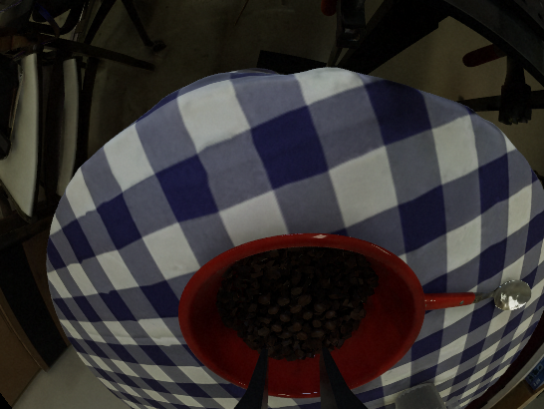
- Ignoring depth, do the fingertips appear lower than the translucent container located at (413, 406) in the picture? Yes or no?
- No.
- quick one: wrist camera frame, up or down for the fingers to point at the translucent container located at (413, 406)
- Down.
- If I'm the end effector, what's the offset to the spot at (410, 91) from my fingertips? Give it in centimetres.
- Right by 8.3 cm, up by 14.3 cm, forward by 5.8 cm.
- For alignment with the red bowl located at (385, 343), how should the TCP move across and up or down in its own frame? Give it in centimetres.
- Right by 7.5 cm, down by 4.4 cm.
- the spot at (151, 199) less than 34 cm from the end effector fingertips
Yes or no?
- Yes.
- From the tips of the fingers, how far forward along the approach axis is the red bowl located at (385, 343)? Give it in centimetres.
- 4.3 cm.
